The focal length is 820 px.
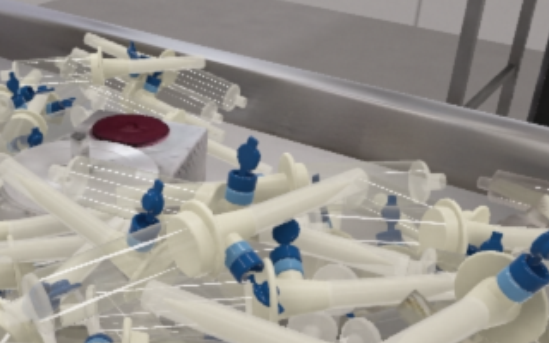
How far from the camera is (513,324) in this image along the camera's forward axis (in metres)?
0.171

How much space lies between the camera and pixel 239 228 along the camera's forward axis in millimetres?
187

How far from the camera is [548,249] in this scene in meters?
0.156

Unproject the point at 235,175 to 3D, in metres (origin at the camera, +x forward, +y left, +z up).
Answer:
(0.203, 0.010, -0.001)

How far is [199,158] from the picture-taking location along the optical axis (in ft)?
1.084

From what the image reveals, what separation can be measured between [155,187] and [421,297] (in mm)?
66

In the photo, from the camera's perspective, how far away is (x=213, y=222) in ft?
0.582

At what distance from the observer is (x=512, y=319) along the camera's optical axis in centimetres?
17.0

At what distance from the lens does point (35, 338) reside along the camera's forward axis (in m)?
0.182

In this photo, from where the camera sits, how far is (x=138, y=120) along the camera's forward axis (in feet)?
1.079

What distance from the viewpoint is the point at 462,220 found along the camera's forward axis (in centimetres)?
22.5

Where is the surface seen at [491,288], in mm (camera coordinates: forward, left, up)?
(165, -42, -23)

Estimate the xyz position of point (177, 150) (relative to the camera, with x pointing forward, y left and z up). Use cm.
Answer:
(31.2, 3.7, 0.8)
